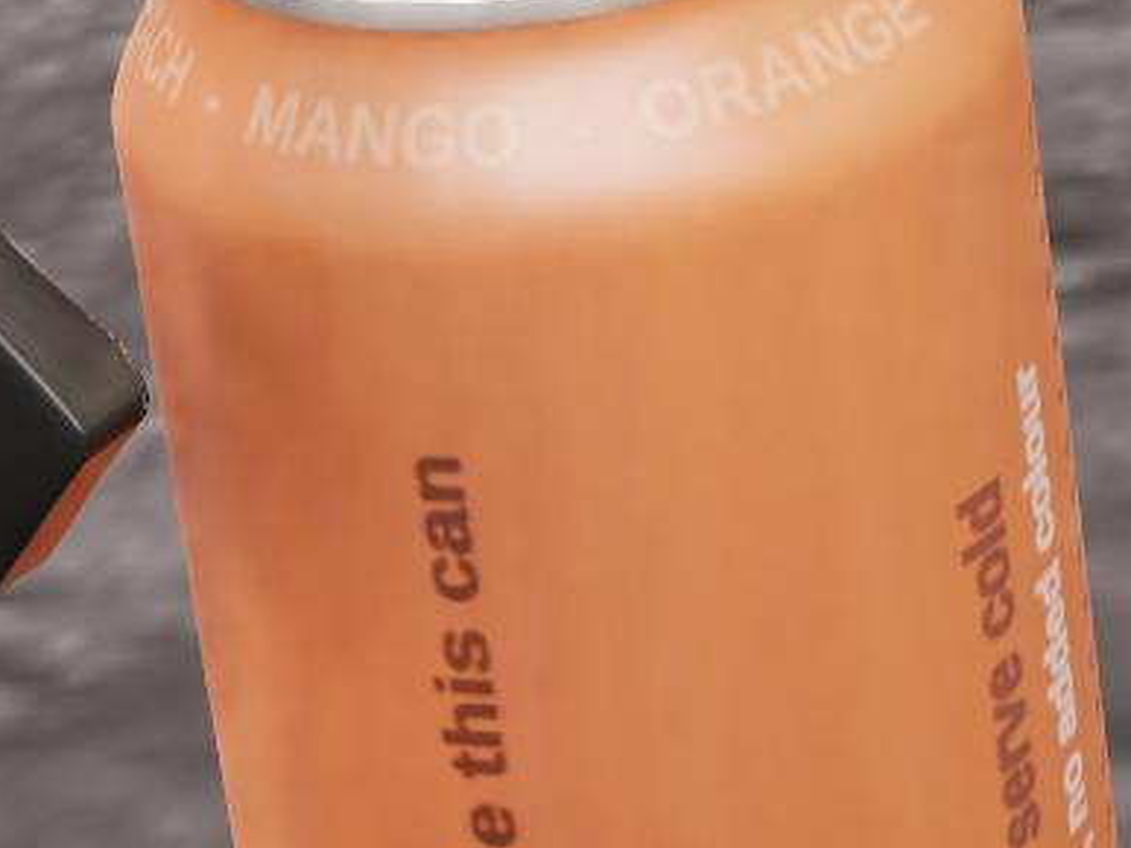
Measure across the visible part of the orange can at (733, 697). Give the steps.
True size ≈ 6.5 cm
Edges: (219, 756), (1095, 656)
Size in the image = √((1095 − 219)² + (756 − 656)²) = 882 px
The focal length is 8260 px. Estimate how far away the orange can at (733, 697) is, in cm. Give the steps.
Distance = focal length × true size / size in the image = 8260 × 6.5 / 882 = 60.9 cm
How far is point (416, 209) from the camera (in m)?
0.569
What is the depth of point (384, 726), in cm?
59.1
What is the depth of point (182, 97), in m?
0.584
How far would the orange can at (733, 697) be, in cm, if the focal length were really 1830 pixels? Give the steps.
Distance = focal length × true size / size in the image = 1830 × 6.5 / 882 = 13.5 cm
